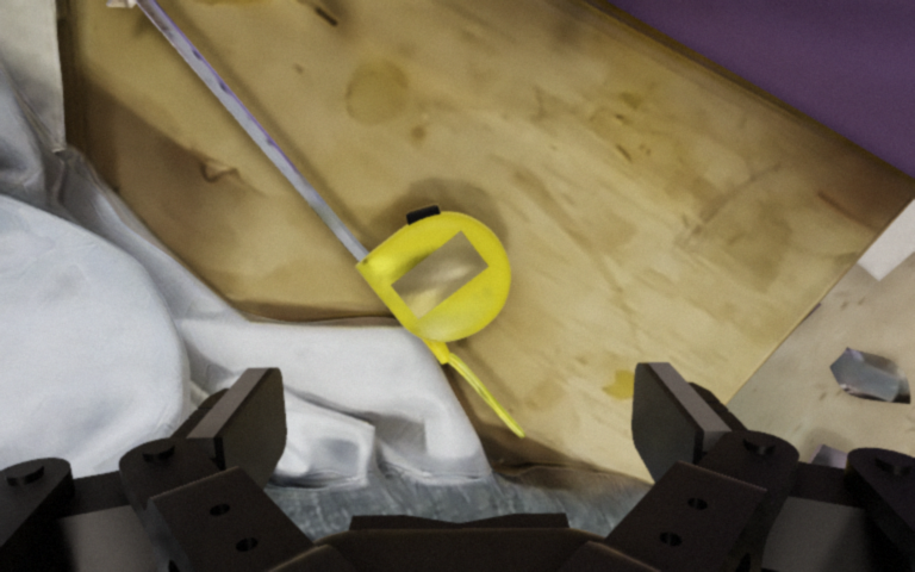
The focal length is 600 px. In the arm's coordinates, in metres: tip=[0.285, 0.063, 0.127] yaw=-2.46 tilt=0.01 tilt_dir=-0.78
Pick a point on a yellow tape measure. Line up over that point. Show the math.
Yellow tape measure: pixel (444, 277)
Where the gripper would land: (458, 282)
Offset right in the picture ≈ -0.006 m
Offset up in the picture ≈ 0.002 m
Picture right, in the arm's axes = (cos(yaw), sin(yaw)) = (cos(-2.46), sin(-2.46)) = (-0.777, -0.630)
Picture up, in the arm's axes = (-sin(yaw), cos(yaw)) = (0.630, -0.777)
Move = offset right × picture right + offset up × picture up = -0.006 × (-0.777, -0.630) + 0.002 × (0.630, -0.777) = (0.006, 0.002) m
Target = tip + move = (0.285, 0.063) + (0.006, 0.002) = (0.291, 0.065) m
Length of the move = √(0.006² + 0.002²) = 0.006 m
Lined up before moving (within 0.02 m)? 0.006 < 0.02, so yes
